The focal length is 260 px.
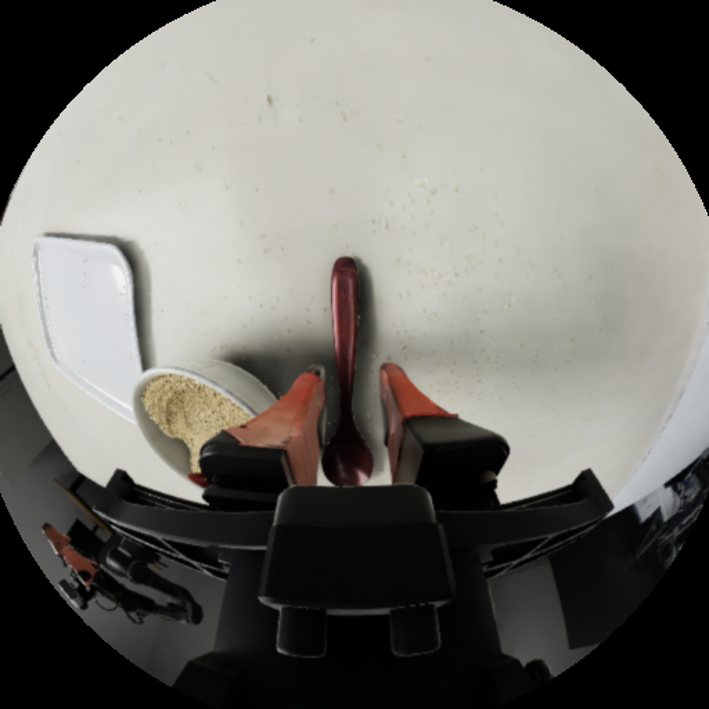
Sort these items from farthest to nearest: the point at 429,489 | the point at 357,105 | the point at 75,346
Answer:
the point at 75,346 → the point at 357,105 → the point at 429,489

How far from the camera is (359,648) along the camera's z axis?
0.68 inches

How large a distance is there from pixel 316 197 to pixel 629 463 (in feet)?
1.598

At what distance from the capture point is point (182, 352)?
0.173m

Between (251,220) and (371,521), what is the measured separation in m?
0.152

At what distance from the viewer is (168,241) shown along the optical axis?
0.440 ft

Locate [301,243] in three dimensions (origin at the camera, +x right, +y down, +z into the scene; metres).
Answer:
(-0.029, -0.061, 0.132)

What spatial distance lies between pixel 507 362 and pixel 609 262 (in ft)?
0.361

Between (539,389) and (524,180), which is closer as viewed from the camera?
(524,180)

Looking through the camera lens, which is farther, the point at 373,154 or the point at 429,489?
the point at 373,154

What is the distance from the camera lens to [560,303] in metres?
0.131

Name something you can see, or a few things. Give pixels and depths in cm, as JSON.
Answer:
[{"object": "white bowl", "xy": [238, 382], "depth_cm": 13.5}, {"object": "white tray", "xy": [94, 362], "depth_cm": 19.1}]

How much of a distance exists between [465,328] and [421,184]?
86 mm

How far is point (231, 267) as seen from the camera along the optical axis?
14.1 centimetres

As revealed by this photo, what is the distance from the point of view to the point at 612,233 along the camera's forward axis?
10.1 centimetres

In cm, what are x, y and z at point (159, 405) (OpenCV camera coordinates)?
(-13.1, 3.4, 14.0)

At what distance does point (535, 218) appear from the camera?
11.1 centimetres

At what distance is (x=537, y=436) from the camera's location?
7.16 inches
